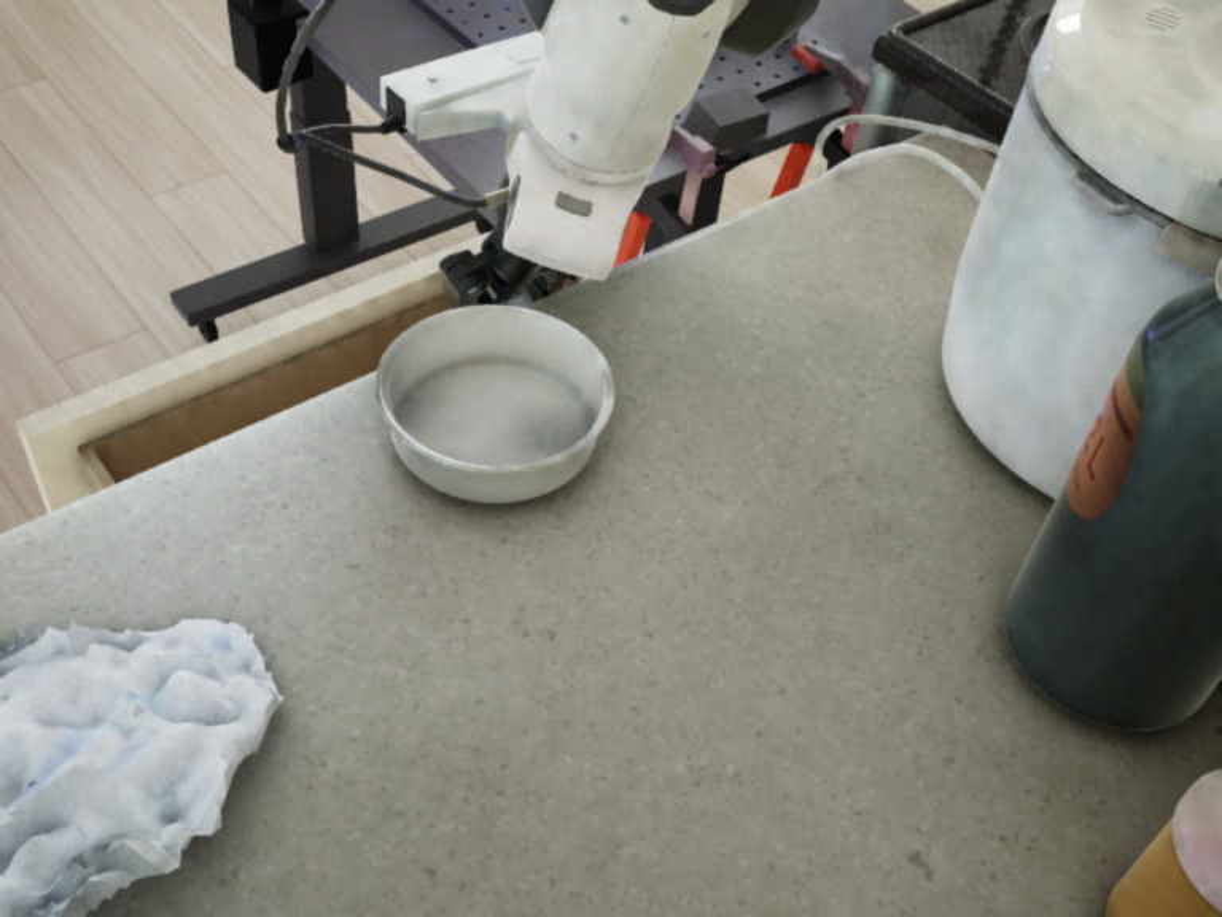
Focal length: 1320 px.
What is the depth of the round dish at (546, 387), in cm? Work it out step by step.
Real span ~ 13.3 cm
Edge pixels: (377, 404), (612, 404)
Span in pixels = 612 - 377 = 235 px
Distance = focal length * real span / span in pixels = 1320 * 13.3 / 235 = 74.7 cm
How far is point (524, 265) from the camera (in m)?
0.862
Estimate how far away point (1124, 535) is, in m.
0.600
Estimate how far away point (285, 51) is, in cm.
129.3
